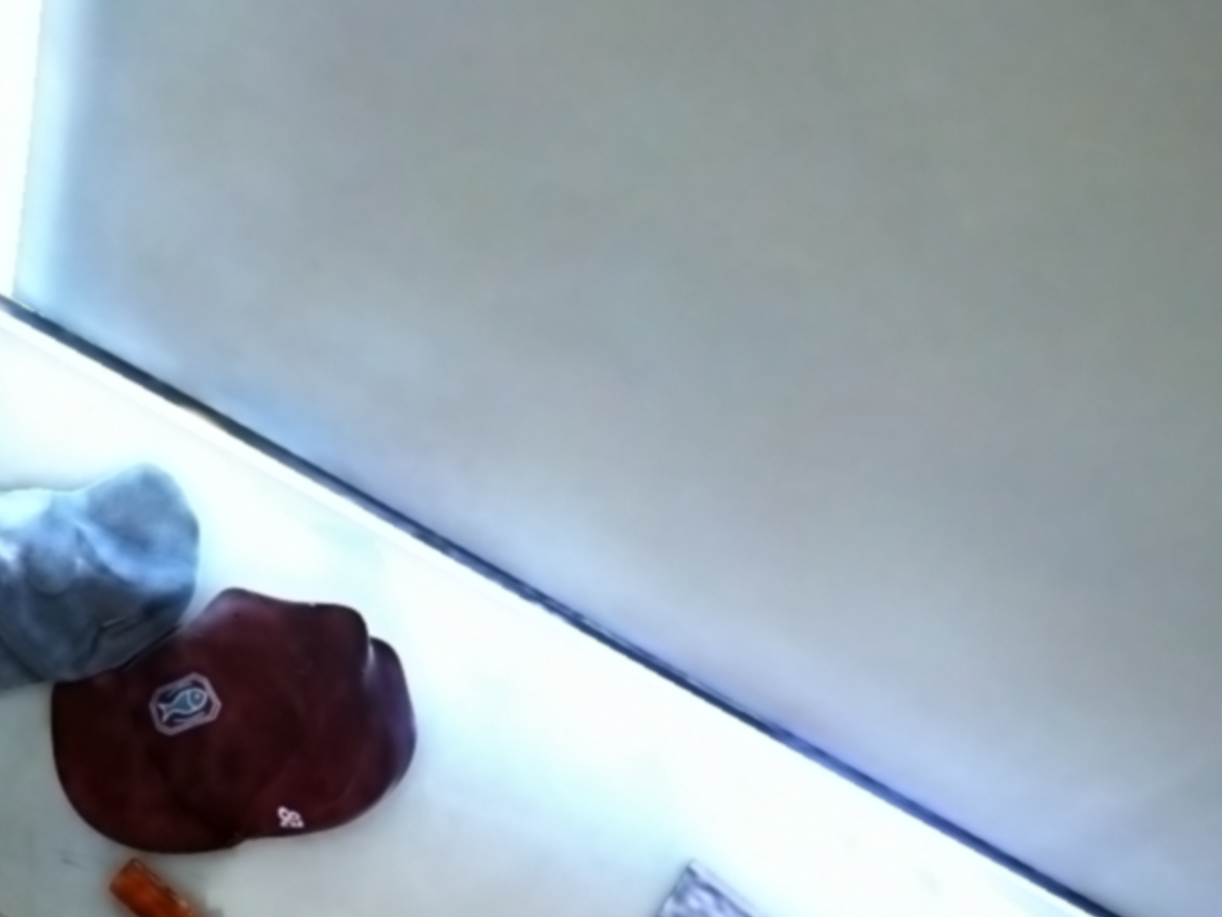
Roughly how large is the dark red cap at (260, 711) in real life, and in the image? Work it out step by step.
Real span ≈ 26.9 cm
Edge pixels: (53, 751), (407, 684)
Span in the image = √((407 − 53)² + (751 − 684)²) = 360 px
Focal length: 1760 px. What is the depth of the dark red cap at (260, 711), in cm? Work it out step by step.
Depth = focal length × real span ÷ span in the image = 1760 × 26.9 ÷ 360 = 131.5 cm
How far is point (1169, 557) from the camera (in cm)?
105.9
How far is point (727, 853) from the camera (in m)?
1.402
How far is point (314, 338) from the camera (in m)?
1.299
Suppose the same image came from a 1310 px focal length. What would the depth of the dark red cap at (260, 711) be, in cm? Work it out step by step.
Depth = focal length × real span ÷ span in the image = 1310 × 26.9 ÷ 360 = 97.9 cm
